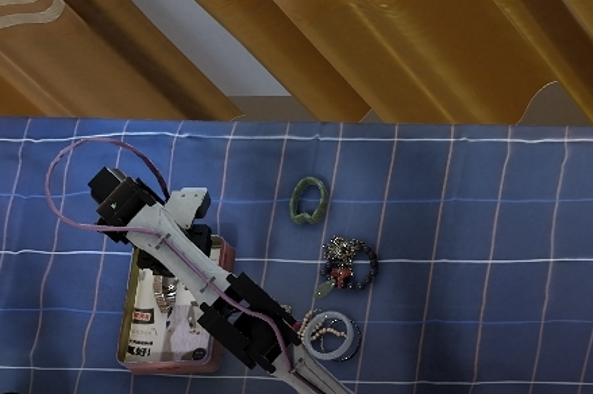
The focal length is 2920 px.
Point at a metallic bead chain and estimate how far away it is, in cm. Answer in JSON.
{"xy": [353, 251], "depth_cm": 437.1}
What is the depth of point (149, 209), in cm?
395.2
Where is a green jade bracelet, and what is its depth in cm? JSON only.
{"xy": [314, 220], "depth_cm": 441.7}
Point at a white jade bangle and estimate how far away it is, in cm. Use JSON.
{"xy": [349, 336], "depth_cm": 430.7}
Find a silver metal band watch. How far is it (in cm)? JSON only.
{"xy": [162, 304], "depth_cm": 444.7}
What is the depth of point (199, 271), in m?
3.889
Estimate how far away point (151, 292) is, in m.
4.482
